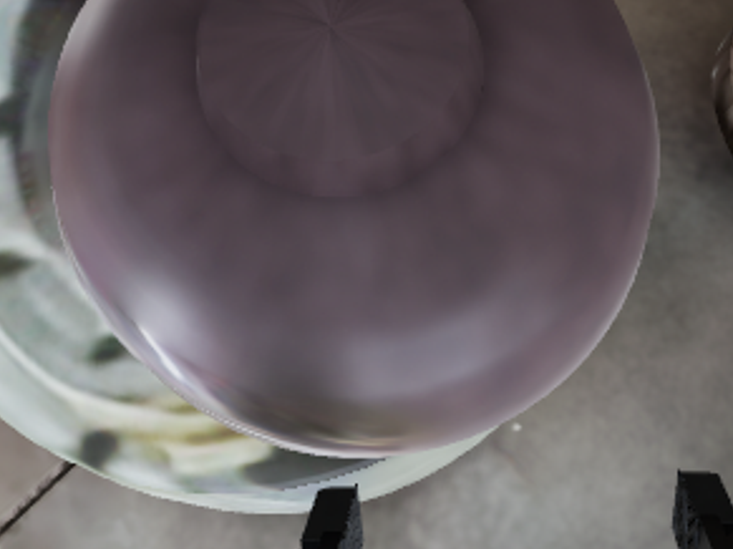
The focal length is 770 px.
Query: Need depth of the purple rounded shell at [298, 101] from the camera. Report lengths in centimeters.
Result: 18.2 cm
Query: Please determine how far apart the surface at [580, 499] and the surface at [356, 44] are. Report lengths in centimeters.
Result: 22.0 cm
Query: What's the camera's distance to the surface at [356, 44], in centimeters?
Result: 18.3 cm
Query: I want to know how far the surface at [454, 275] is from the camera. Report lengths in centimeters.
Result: 18.6 cm
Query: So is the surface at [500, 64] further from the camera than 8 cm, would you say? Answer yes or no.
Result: yes
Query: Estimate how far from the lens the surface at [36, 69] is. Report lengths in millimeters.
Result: 316 mm
